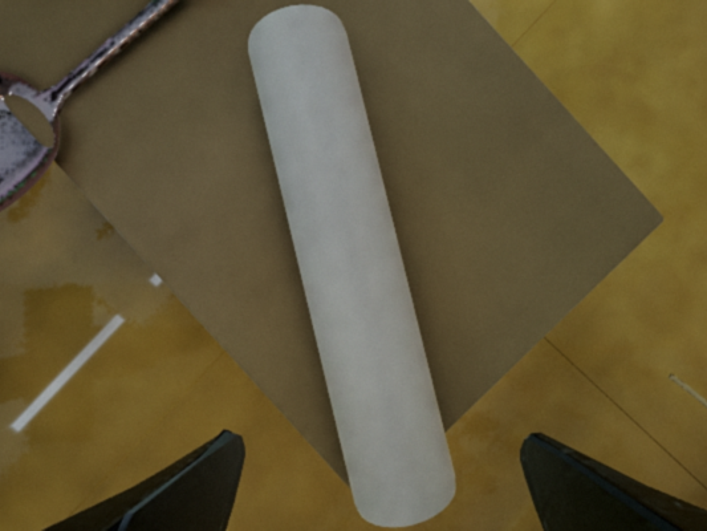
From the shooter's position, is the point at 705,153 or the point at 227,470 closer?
the point at 227,470

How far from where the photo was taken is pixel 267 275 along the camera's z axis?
10.15 inches

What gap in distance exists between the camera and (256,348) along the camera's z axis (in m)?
0.255

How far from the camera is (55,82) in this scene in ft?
0.853

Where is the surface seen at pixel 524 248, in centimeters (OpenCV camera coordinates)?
(12.2, -1.2, 26.4)

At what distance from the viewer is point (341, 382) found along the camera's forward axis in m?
0.204

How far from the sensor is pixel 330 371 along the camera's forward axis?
8.23 inches

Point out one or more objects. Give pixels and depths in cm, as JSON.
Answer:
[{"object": "white roll", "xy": [385, 461], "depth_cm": 19.6}]

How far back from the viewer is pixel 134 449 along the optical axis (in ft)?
1.278

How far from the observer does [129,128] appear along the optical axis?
260 mm

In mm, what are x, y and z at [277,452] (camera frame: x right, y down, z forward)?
(-78, 194, 393)

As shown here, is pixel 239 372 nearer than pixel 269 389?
No

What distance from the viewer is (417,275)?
0.856 feet

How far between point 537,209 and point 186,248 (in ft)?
0.810

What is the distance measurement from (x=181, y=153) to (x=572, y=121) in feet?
0.915

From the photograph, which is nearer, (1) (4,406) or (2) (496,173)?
(2) (496,173)

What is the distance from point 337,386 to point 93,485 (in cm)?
34.7

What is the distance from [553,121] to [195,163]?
0.840ft
